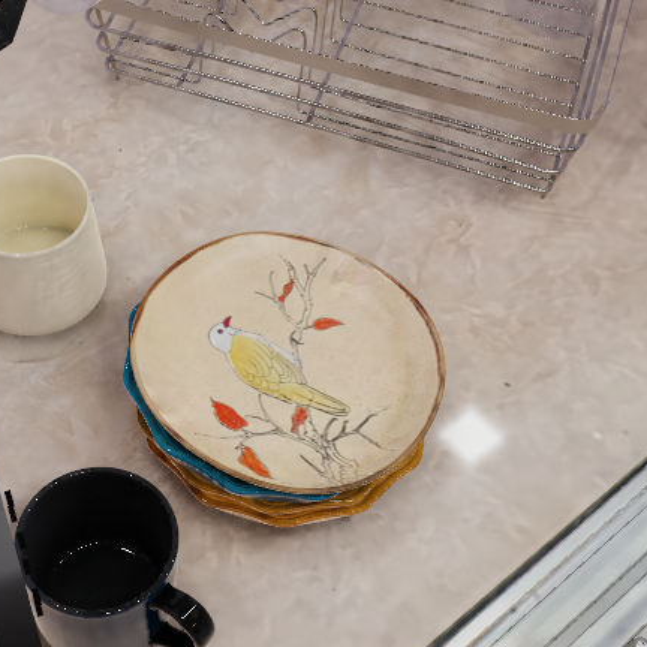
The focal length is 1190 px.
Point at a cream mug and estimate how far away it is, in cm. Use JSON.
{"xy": [18, 277], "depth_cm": 78.0}
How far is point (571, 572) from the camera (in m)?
0.756
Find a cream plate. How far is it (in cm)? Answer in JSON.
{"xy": [316, 361], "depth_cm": 76.9}
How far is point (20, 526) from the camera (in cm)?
65.3
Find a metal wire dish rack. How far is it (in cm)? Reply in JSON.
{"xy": [235, 41], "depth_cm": 86.2}
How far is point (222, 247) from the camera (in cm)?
79.9
